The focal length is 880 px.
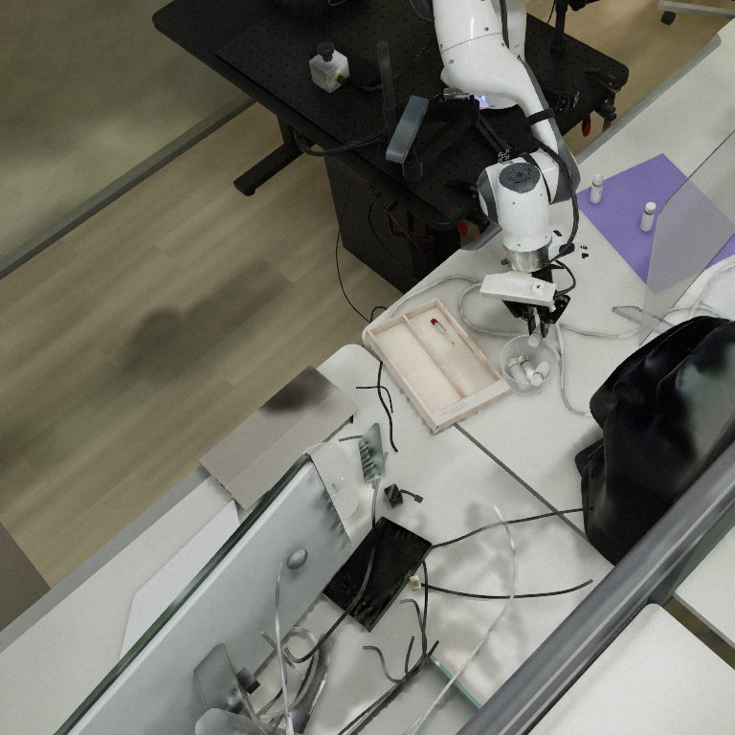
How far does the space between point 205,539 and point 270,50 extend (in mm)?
1380

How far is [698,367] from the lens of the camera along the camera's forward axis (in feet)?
4.21

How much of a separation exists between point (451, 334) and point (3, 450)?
5.188 ft

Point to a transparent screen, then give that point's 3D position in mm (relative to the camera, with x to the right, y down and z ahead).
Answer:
(709,217), at (679, -297, 1741)

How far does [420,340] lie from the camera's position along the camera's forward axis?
73.32 inches

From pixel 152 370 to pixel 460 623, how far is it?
1.56 metres

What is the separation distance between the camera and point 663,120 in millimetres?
2148

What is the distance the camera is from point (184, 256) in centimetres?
303.7

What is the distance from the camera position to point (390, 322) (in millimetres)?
1887

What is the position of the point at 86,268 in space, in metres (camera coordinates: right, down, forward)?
(-0.980, -0.346, 3.060)

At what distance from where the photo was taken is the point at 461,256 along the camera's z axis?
200.3 cm

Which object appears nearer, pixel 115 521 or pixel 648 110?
pixel 648 110

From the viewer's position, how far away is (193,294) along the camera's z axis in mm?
2949

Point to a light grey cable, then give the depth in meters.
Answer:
[705,289], 1.869 meters

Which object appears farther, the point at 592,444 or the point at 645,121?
the point at 645,121

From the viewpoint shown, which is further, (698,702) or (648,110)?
(648,110)

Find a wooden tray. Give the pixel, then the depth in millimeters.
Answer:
(464, 369), 1842 millimeters

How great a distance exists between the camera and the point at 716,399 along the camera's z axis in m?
1.26

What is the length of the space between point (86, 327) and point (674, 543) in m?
2.22

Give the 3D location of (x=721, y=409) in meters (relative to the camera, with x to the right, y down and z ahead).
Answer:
(0.507, 0.060, 1.258)

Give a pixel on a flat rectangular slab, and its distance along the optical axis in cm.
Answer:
(240,461), 173.8 cm
